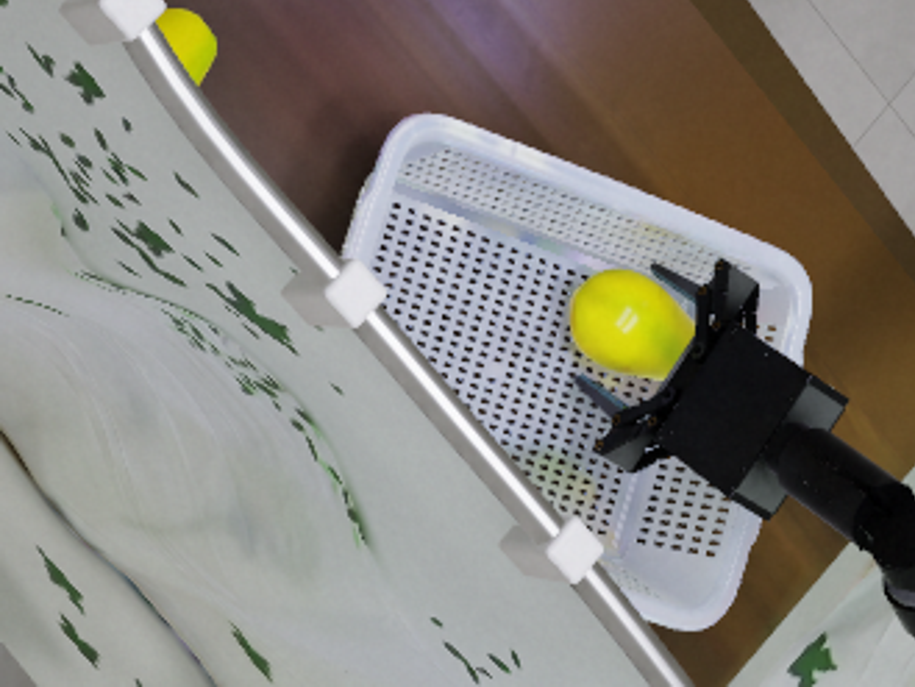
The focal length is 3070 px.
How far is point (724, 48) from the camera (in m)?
2.172
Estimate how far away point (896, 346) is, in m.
2.247
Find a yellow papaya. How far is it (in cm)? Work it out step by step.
Location: (607, 307)
Opposite edges: (600, 364), (656, 281)
Size in the image = sqrt((656 - 600)^2 + (364 - 281)^2) = 100 px
Physical size: about 6.7 cm
Depth = focal length * physical size / size in the image = 3070 * 6.7 / 100 = 205.7 cm
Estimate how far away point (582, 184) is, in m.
1.983
